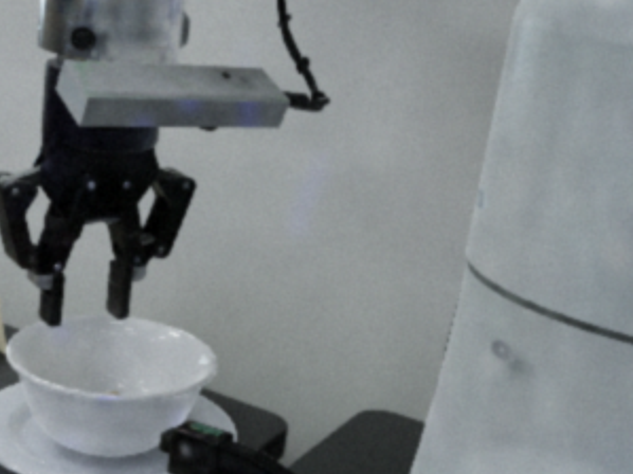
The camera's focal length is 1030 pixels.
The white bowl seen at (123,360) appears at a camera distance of 77 centimetres.
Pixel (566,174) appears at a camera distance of 25 centimetres.
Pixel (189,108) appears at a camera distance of 57 centimetres.
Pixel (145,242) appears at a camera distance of 70 centimetres.
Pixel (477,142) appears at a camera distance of 82 centimetres.
